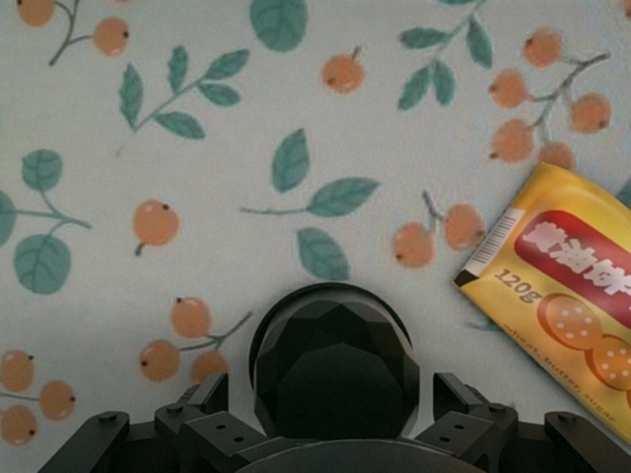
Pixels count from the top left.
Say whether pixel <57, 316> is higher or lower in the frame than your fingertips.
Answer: Higher
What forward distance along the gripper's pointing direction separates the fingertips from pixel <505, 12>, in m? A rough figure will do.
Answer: Approximately 0.05 metres
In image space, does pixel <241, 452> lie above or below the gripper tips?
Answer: Below
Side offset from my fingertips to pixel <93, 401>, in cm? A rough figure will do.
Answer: 13 centimetres left
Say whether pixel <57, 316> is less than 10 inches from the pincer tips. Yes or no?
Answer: Yes
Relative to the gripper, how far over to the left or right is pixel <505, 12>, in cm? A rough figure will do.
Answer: 10 centimetres right
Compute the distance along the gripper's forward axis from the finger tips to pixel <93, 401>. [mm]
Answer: Approximately 47 millimetres
